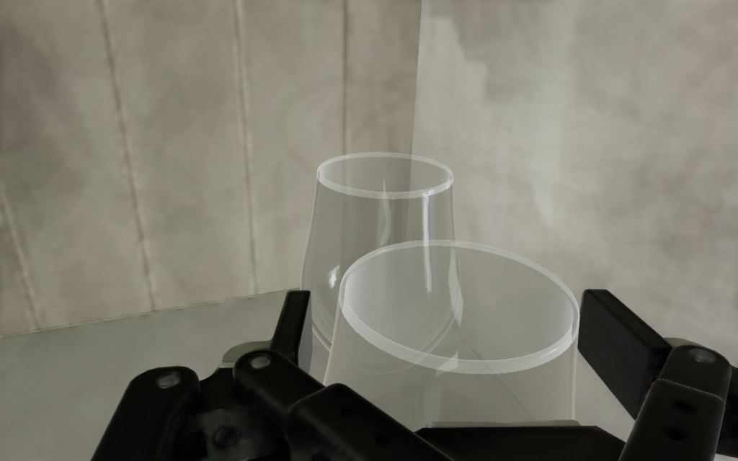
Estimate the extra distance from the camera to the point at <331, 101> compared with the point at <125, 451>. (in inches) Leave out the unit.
8.9
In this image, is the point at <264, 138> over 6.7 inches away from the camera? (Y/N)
Y
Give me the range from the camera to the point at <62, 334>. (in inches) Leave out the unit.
11.8
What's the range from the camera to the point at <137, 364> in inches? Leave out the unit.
10.9
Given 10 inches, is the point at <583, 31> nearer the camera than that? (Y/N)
Y
